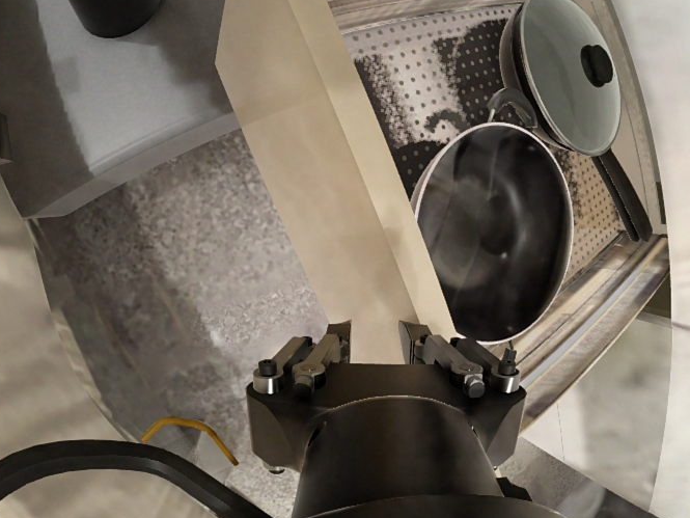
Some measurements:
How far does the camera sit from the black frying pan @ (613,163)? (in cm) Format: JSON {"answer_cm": 42.7}
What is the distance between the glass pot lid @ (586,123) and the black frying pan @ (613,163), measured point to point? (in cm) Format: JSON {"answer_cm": 9.6}
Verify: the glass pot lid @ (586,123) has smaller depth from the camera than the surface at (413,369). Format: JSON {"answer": false}
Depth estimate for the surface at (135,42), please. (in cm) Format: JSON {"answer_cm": 44.3}
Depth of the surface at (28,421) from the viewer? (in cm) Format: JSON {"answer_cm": 20.4}
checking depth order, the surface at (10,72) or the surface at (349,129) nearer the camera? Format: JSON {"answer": "surface at (349,129)"}
